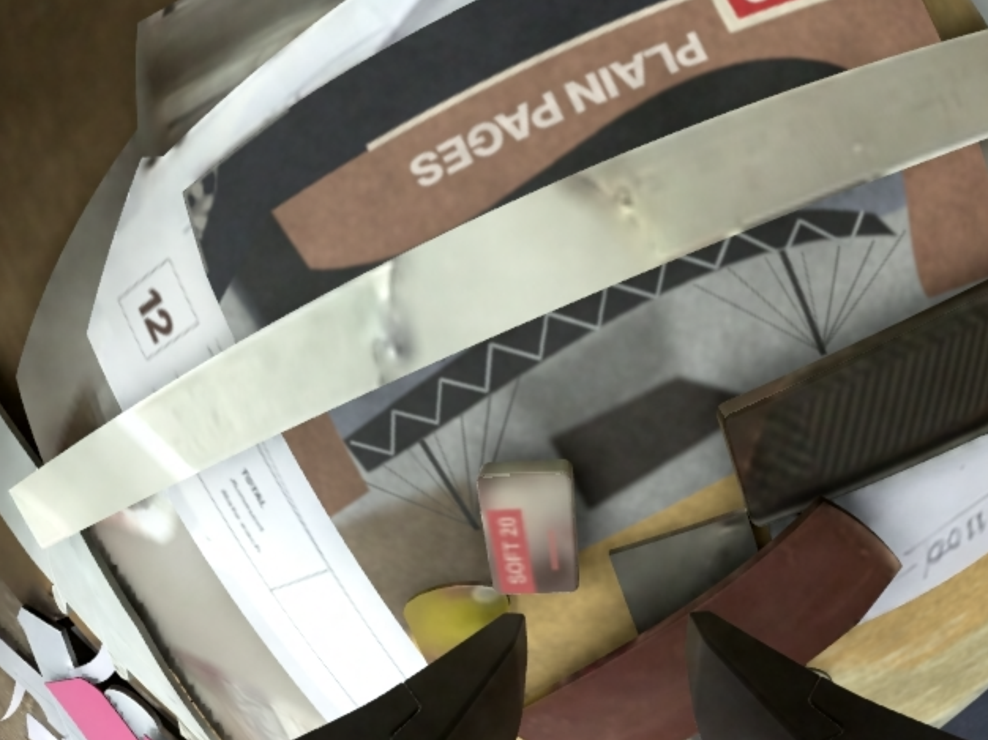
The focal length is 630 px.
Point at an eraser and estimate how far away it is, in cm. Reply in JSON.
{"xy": [542, 491], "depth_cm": 13.3}
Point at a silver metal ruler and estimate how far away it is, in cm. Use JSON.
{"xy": [379, 310], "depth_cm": 13.0}
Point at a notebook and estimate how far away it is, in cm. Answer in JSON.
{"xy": [390, 144], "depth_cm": 12.2}
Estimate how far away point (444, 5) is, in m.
0.12
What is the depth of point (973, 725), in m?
0.17
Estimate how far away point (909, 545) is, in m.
0.15
